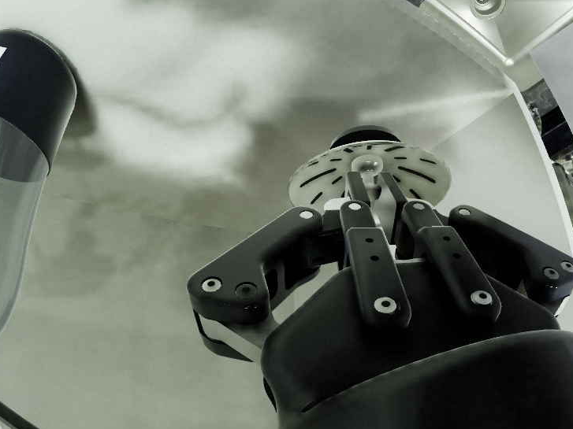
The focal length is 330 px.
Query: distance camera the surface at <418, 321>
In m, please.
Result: Roughly 0.075 m from the viewpoint.
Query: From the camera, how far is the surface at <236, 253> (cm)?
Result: It's about 9.9 cm away.
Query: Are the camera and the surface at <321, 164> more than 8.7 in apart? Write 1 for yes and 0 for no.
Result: 0
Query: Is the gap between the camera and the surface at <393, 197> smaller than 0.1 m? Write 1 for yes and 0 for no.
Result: 0
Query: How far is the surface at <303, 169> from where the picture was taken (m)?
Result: Looks like 0.156 m.
